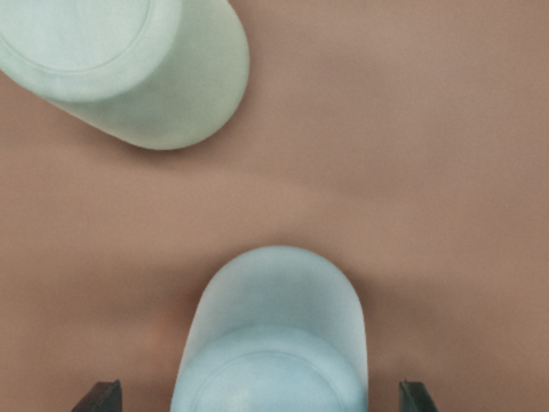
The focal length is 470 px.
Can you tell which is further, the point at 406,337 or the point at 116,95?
the point at 406,337

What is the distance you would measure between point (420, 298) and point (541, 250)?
59mm

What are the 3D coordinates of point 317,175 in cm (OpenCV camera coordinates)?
(1.9, -1.4, 21.0)

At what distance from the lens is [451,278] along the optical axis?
210 millimetres

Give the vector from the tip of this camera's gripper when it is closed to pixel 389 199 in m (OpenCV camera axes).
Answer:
(0.054, -0.066, 0.051)

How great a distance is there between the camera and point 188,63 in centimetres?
14.3

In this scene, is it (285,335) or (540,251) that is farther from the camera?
(540,251)

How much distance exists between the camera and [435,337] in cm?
21.3

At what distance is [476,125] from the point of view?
204mm

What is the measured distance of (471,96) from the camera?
0.203 m

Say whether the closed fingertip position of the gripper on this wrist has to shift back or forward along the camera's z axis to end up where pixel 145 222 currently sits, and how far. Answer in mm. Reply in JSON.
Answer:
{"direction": "forward", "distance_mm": 58}

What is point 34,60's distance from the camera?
127mm

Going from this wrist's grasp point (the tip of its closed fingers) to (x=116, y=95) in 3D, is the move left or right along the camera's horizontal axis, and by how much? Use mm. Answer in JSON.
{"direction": "left", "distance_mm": 41}

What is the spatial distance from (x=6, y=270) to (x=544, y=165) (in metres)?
0.246

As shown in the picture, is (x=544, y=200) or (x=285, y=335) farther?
(x=544, y=200)

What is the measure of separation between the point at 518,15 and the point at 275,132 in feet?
0.387

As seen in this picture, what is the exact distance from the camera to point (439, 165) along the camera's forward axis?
20.6 cm

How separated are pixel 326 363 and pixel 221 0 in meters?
0.129

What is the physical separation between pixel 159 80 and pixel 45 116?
103mm

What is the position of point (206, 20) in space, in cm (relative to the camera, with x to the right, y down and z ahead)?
(-2.1, -5.7, 14.6)

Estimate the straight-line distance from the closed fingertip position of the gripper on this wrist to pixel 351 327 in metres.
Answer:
0.036

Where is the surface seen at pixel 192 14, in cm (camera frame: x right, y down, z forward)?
(-2.3, -5.4, 13.5)

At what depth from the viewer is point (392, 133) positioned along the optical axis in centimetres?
20.6

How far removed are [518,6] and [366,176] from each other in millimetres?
99

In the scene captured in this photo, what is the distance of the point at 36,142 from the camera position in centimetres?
21.5
